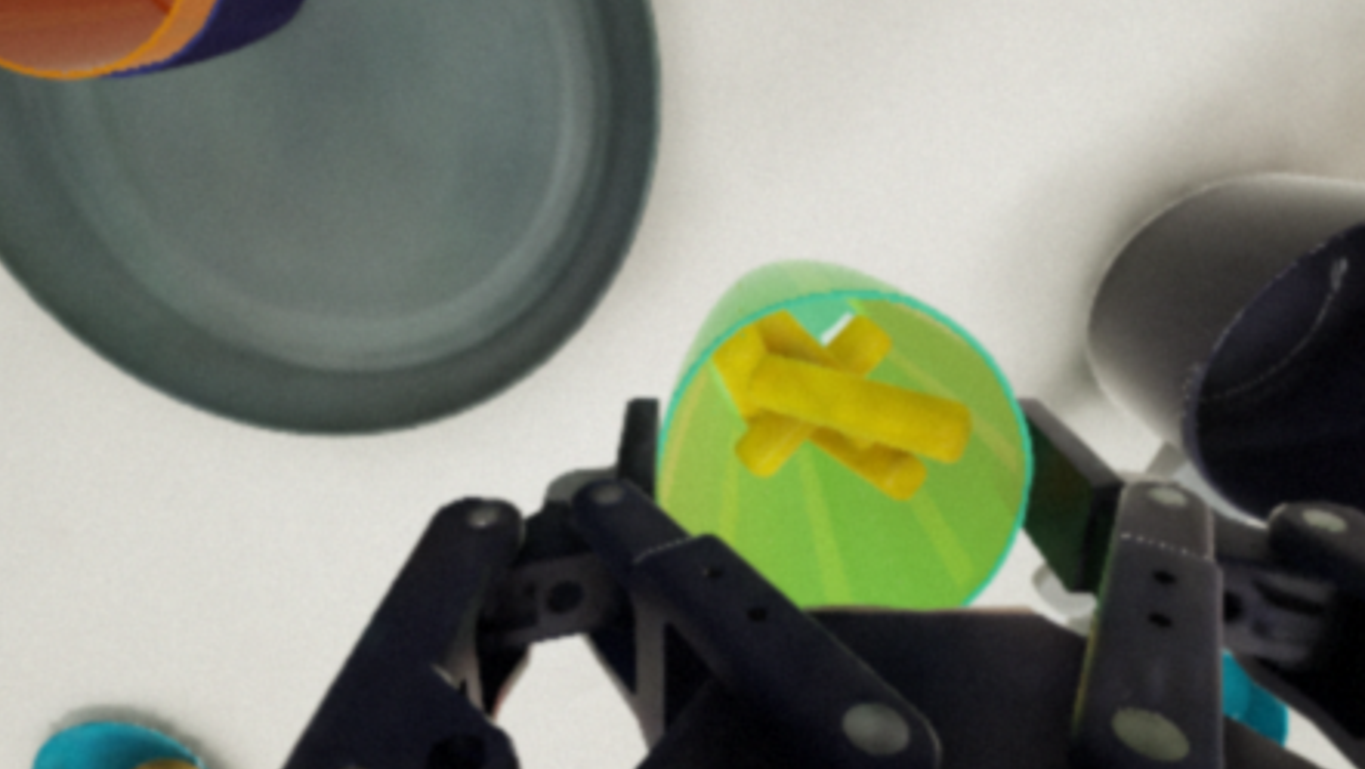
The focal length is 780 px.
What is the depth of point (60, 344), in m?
0.33
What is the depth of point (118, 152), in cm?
29.6
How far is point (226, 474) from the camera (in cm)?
35.1
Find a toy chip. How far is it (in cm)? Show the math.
Position in the image: (937, 433)
Endpoints: (751, 373), (969, 437)
Size in pixels = √((969 − 751)² + (437 − 373)²) = 227 px
Physical size ≈ 5.0 cm
Depth = focal length × physical size ÷ size in pixels = 780 × 5.0 ÷ 227 = 17.2 cm
